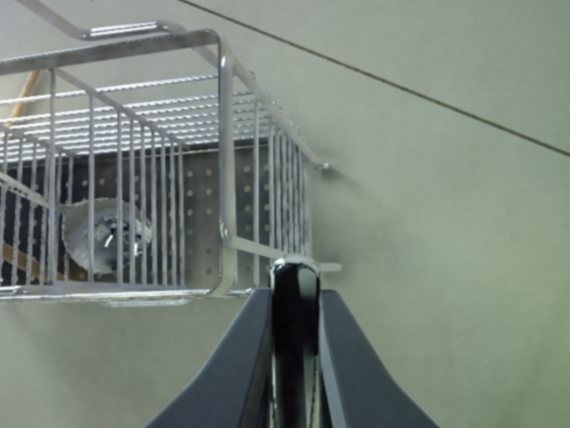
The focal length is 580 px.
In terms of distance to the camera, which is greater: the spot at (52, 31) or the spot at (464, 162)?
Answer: the spot at (52, 31)
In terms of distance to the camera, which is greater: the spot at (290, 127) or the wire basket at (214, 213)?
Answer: the wire basket at (214, 213)
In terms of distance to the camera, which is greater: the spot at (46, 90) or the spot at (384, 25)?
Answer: the spot at (46, 90)
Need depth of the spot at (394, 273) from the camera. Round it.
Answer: 30 cm
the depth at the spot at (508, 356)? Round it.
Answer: 28 cm
